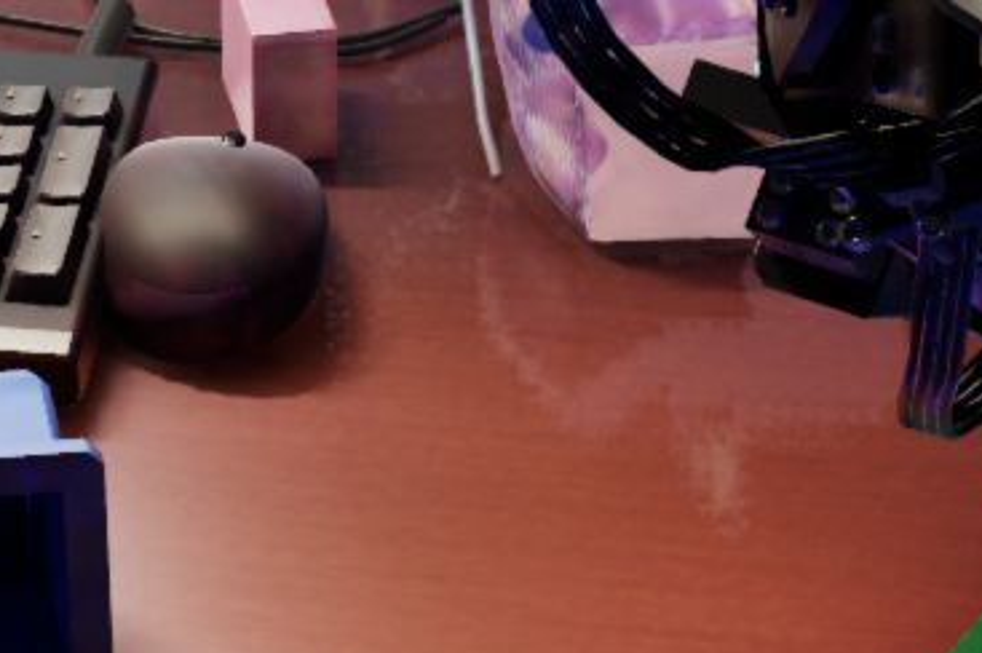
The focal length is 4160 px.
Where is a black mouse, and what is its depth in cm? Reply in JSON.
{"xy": [175, 236], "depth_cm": 108.9}
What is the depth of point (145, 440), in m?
1.065
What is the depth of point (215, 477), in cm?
105.2
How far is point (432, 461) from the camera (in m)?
1.062
